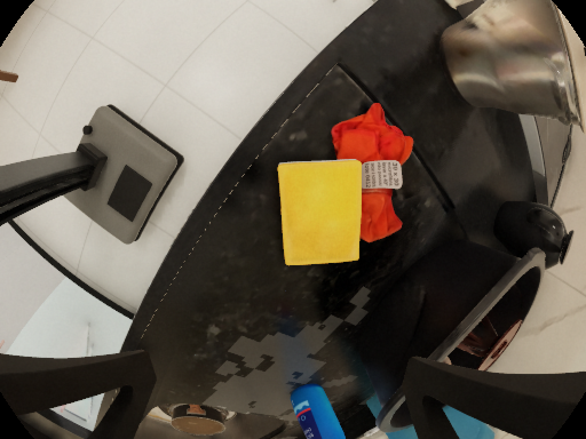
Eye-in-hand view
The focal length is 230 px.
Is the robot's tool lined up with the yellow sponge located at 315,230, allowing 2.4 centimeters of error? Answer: No
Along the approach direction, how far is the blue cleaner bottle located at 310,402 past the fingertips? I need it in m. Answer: Approx. 0.243 meters
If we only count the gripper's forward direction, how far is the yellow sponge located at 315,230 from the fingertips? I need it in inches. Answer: Approx. 6.5 inches
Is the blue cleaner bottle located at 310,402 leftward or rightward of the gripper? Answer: Right
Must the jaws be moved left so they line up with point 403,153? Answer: No
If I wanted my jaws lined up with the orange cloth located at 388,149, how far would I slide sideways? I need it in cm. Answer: Right by 10.2 centimeters
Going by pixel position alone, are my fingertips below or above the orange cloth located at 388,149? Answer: Below
